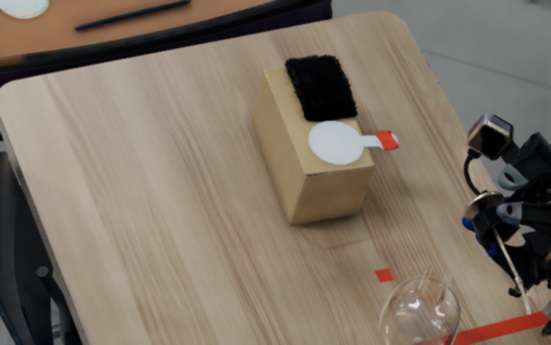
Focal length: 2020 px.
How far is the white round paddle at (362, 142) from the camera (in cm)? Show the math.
Physical size ~ 11.8 cm
Opposite edges: (308, 142), (398, 142)
Size in pixels = 398 - 308 = 90 px
Depth = focal length * physical size / size in pixels = 2020 * 11.8 / 90 = 264.8 cm
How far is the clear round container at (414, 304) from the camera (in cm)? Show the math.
Physical size ~ 9.1 cm
Opposite edges: (385, 304), (459, 304)
Size in pixels = 459 - 385 = 74 px
Depth = focal length * physical size / size in pixels = 2020 * 9.1 / 74 = 248.4 cm
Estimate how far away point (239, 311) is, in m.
2.497
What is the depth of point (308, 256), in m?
2.566
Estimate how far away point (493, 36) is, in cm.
386.9
